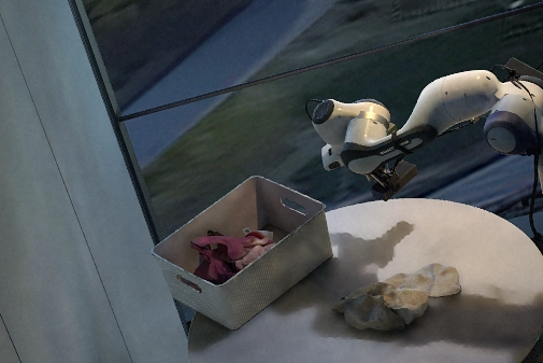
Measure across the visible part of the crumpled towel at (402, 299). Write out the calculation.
True span ≈ 30.3 cm
Opposite edges: (346, 321), (459, 279)
Span in the image = √((459 - 346)² + (321 - 279)²) = 121 px
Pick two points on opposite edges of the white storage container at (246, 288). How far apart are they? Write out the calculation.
True span ≈ 44.1 cm
Opposite edges: (178, 301), (314, 199)
Span in the image = √((314 - 178)² + (301 - 199)²) = 170 px
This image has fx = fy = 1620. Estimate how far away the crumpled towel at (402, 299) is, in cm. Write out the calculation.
Depth = focal length × true span / span in the image = 1620 × 30.3 / 121 = 405.7 cm
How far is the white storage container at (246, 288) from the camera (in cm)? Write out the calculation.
Depth = focal length × true span / span in the image = 1620 × 44.1 / 170 = 420.2 cm
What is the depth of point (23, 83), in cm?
401.5
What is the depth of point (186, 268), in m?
4.279
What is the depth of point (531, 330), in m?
3.782
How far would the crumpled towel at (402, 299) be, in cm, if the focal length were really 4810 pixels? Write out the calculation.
Depth = focal length × true span / span in the image = 4810 × 30.3 / 121 = 1204.5 cm
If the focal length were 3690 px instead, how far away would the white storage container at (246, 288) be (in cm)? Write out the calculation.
Depth = focal length × true span / span in the image = 3690 × 44.1 / 170 = 957.2 cm
